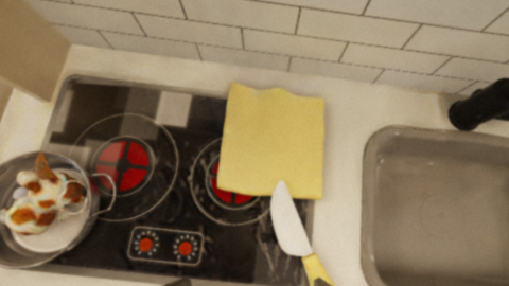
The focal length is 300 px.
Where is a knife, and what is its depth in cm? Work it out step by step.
Position in the image: (281, 206)
Endpoints: (283, 250), (307, 238)
Size in pixels = √((307 - 283)² + (250 - 238)²) = 27 px
Physical size ≈ 2.5 cm
Distance = focal length · physical size / size in pixels = 300 · 2.5 / 27 = 27.8 cm
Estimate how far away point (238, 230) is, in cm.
28.9
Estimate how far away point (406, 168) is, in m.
0.387
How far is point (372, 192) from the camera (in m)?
0.306
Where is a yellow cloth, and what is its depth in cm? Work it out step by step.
Position in the image: (253, 147)
Endpoints: (268, 195), (282, 88)
Size in pixels = √((282 - 268)² + (195 - 88)²) = 108 px
Physical size ≈ 11.5 cm
Distance = focal length · physical size / size in pixels = 300 · 11.5 / 108 = 31.9 cm
